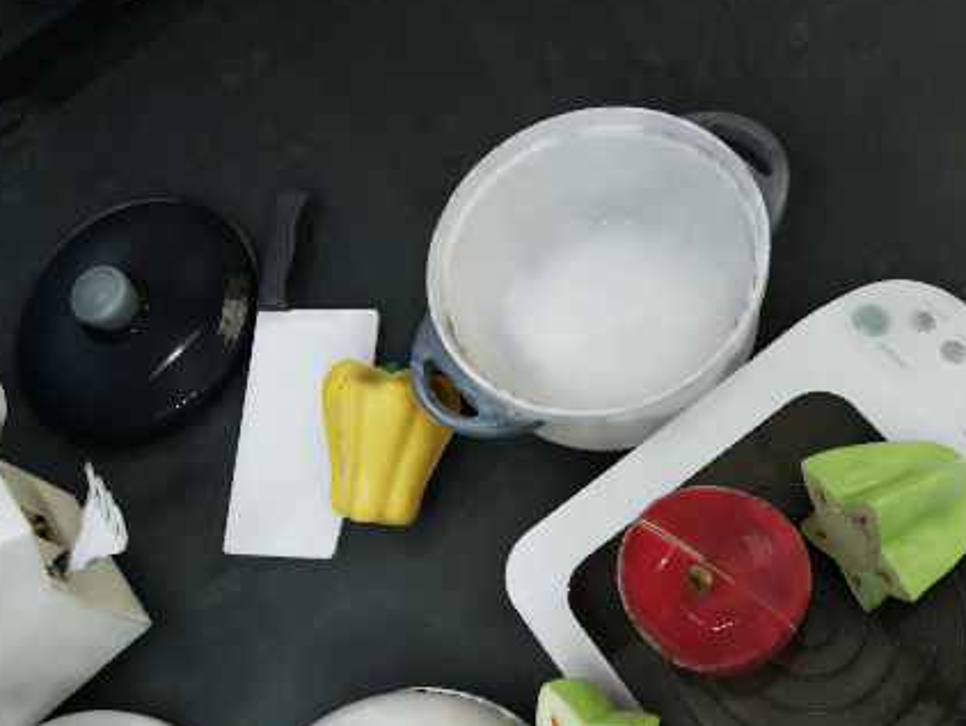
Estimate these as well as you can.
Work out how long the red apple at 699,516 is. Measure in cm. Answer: 4.5
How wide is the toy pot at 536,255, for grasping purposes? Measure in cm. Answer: 11.8
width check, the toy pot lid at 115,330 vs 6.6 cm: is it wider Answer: yes
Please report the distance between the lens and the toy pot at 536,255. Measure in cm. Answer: 43.1
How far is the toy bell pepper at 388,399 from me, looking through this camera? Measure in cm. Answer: 38.0
